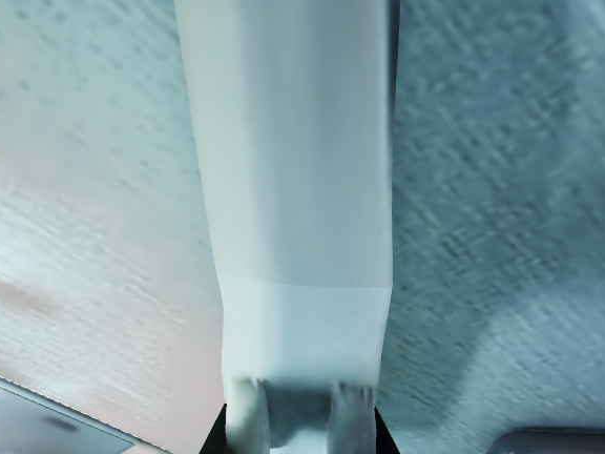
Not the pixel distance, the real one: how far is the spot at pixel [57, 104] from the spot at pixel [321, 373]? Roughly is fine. I'd say 9 cm.
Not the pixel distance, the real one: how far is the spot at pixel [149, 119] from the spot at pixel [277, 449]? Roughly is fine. I'd say 9 cm.
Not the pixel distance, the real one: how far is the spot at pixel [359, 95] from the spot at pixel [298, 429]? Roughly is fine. I'd say 9 cm.
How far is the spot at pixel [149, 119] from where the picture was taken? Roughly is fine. Roughly 13 cm.
